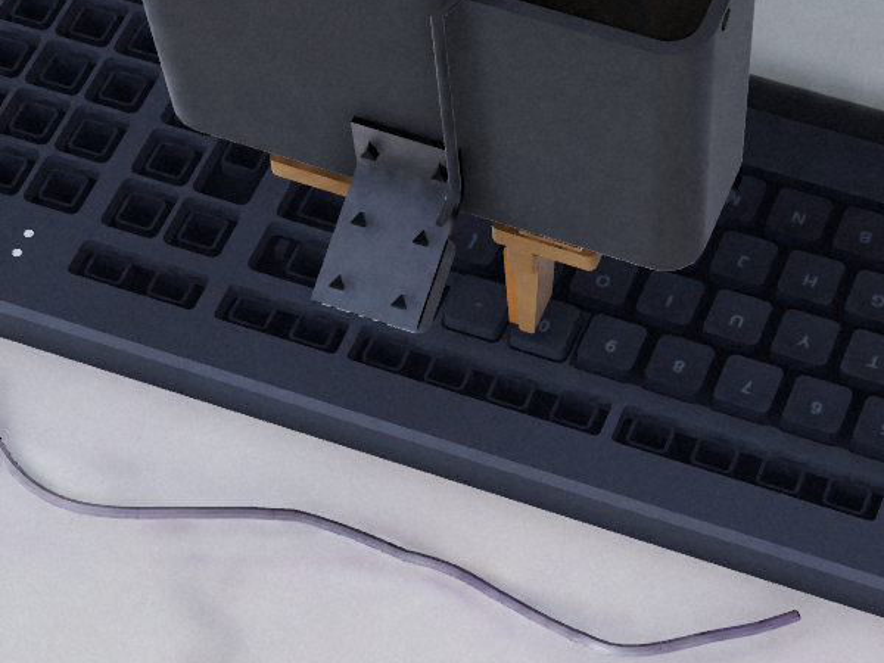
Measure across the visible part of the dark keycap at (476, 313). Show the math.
True size ≈ 1.6 cm
Edges: (470, 334), (486, 280)
Size in the image = √((486 − 470)² + (334 − 280)²) = 56 px
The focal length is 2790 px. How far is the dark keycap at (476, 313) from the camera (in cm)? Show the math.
Distance from the camera = focal length × true size ÷ size in the image = 2790 × 1.6 ÷ 56 = 79.7 cm
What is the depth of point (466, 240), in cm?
76.5
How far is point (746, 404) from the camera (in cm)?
73.2
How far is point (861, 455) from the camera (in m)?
0.73
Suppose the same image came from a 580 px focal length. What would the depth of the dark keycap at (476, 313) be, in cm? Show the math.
Distance from the camera = focal length × true size ÷ size in the image = 580 × 1.6 ÷ 56 = 16.6 cm
